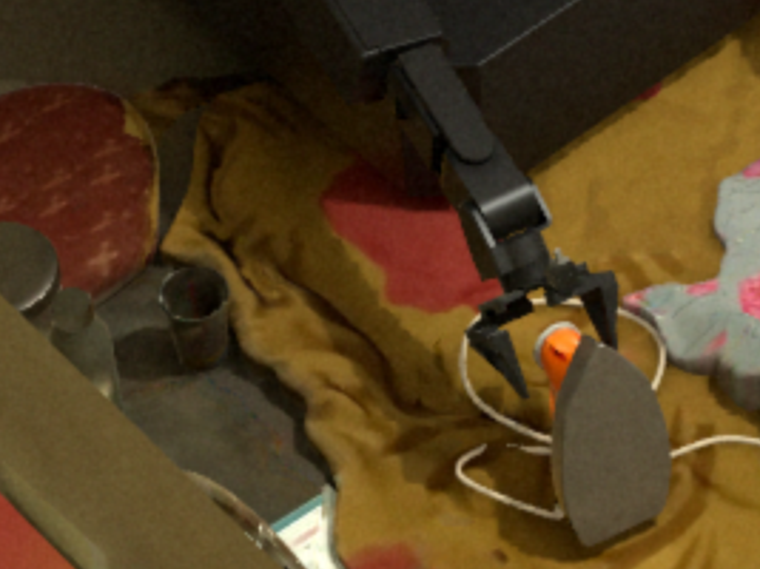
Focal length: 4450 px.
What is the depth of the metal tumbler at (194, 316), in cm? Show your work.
Physical size ≈ 10.7 cm
Opposite edges: (194, 268), (194, 369)
Apparent size = 369 - 268 = 101 px
Distance from the camera = focal length × physical size / apparent size = 4450 × 10.7 / 101 = 471.4 cm
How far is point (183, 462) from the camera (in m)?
4.522
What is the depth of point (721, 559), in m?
4.400
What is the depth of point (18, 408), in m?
4.299
